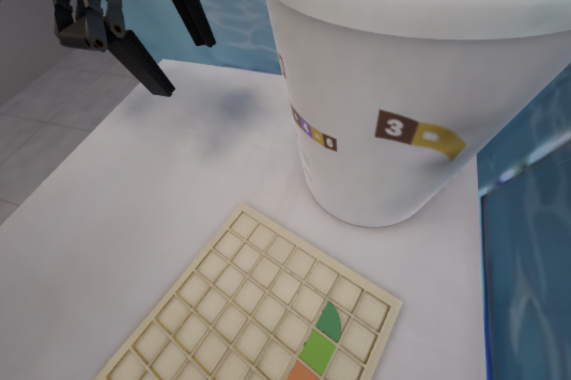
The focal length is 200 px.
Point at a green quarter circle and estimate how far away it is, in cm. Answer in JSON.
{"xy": [333, 326], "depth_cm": 20.0}
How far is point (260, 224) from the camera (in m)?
0.255
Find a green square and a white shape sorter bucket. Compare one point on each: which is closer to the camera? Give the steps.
Green square: pixel (317, 353), depth ≈ 19.1 cm
White shape sorter bucket: pixel (405, 103), depth ≈ 8.8 cm
Compare the depths: 8.8 < 19.1
Closer to the camera: white shape sorter bucket
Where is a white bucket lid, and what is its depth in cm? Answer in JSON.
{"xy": [382, 1], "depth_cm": 6.1}
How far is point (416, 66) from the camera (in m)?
0.074
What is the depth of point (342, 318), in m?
0.204
